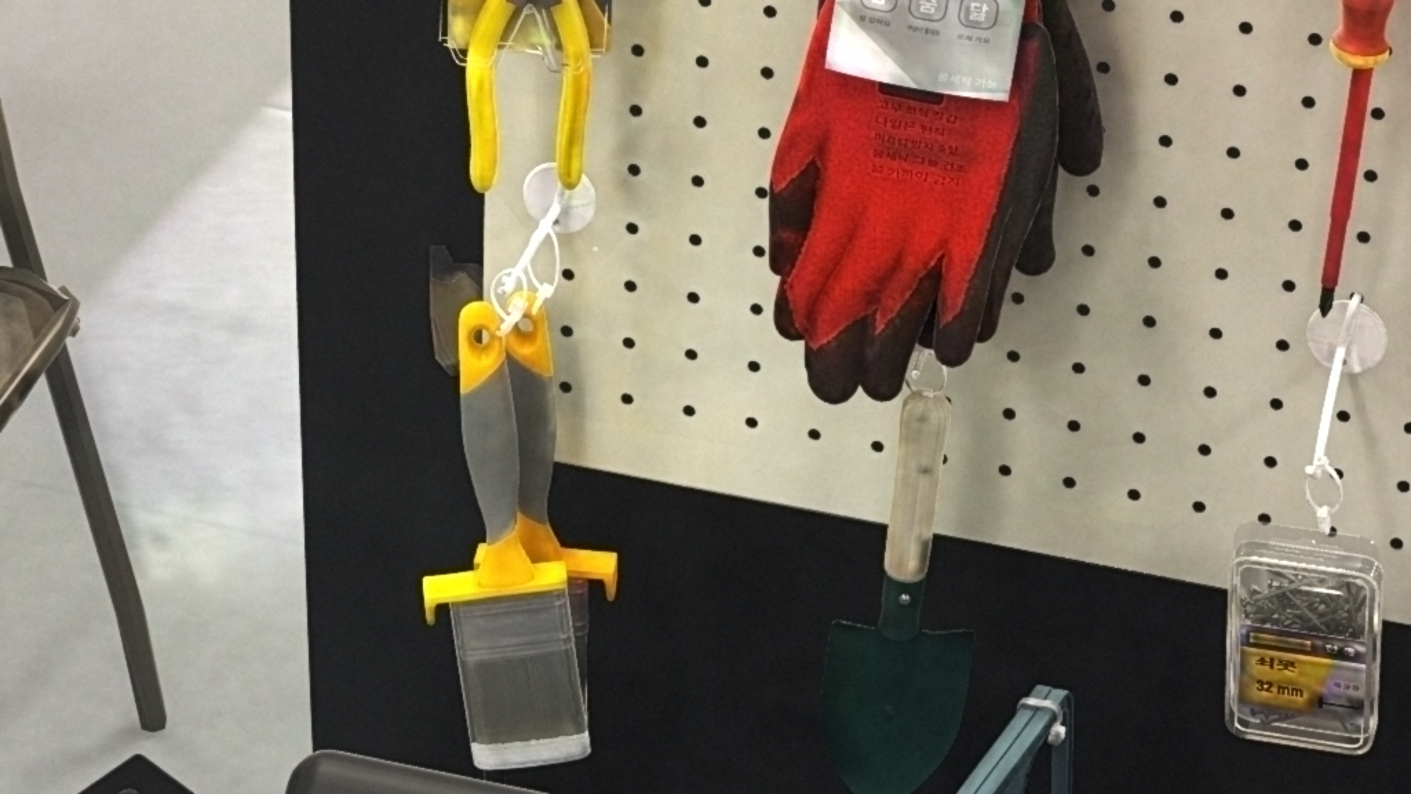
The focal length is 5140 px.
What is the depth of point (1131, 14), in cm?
212.7
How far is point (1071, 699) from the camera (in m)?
2.19
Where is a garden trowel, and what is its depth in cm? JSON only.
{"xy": [878, 707], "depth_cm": 224.2}
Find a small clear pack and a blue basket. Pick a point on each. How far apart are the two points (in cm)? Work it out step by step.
Small clear pack: pixel (1322, 656), depth ≈ 213.6 cm
Blue basket: pixel (995, 765), depth ≈ 213.9 cm
Offset across the image ≈ 14.3 cm
Depth offset = 213.9 − 213.6 = 0.3 cm
Total distance = √(offset across the image² + depth offset²) = √(14.3² + 0.3²) = 14.3 cm
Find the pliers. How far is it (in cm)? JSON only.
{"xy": [524, 24], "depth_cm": 213.2}
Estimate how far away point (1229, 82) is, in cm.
212.9
